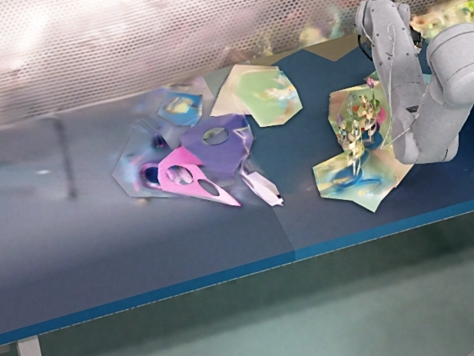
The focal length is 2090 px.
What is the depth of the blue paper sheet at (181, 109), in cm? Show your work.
Real size ≈ 9.2 cm
Opposite edges: (159, 107), (201, 111)
Apparent size = √((201 − 159)² + (111 − 107)²) = 42 px
Depth = focal length × real size ÷ apparent size = 2090 × 9.2 ÷ 42 = 457.8 cm
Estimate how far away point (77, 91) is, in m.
4.469
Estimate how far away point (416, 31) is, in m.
4.399
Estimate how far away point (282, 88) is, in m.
4.503
